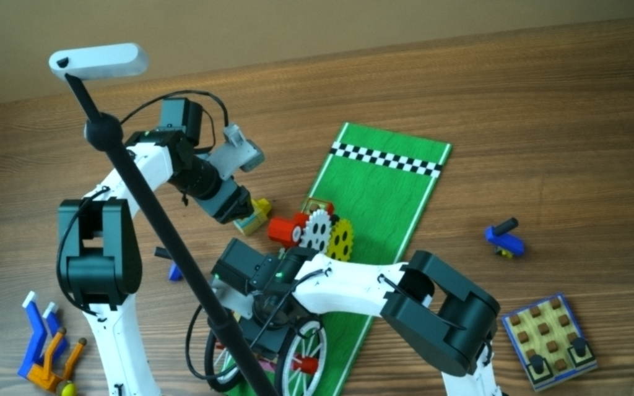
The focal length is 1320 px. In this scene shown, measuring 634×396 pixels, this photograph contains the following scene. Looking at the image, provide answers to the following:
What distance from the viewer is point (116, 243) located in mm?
1710

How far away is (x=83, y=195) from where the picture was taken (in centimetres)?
232.5

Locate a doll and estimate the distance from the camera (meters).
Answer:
(32,370), 2.087 meters

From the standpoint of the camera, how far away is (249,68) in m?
2.391

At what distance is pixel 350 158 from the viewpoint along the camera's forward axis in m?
2.212

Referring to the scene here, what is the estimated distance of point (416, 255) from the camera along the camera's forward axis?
1518 millimetres

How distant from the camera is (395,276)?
1521 millimetres

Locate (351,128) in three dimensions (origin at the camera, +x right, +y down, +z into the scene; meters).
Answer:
(0.058, -0.118, 2.247)

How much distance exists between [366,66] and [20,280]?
70.5cm

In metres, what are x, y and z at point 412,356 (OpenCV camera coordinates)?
(0.143, 0.237, 1.979)

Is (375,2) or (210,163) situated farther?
(375,2)

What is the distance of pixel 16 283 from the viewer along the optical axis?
2254 millimetres

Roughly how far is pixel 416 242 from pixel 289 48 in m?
0.476

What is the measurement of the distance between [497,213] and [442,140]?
179 millimetres

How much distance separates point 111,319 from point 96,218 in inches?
5.33

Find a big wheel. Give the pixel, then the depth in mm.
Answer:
[288,345], 1869 mm

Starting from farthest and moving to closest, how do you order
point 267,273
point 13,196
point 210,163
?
point 13,196
point 210,163
point 267,273

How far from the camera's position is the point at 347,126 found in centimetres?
225.1
